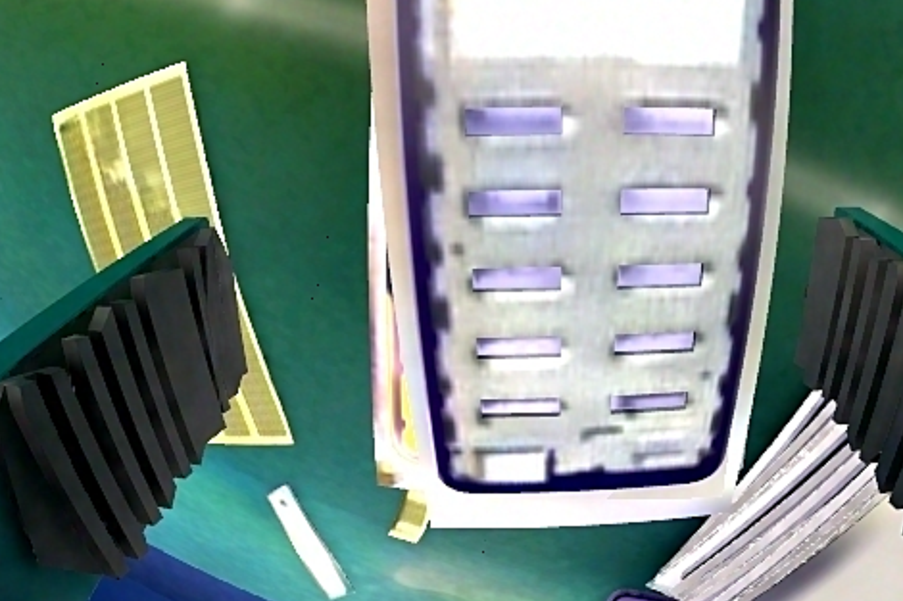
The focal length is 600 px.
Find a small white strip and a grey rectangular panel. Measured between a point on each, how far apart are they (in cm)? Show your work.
Small white strip: pixel (296, 527), depth ≈ 31.6 cm
Grey rectangular panel: pixel (554, 323), depth ≈ 13.1 cm
Gap across the image ≈ 21.4 cm
Depth gap = 31.6 - 13.1 = 18.5 cm
Total distance = √(gap across the image² + depth gap²) = √(21.4² + 18.5²) = 28.3 cm
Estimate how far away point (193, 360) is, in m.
0.063
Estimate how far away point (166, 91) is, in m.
0.234
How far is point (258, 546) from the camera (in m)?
0.328
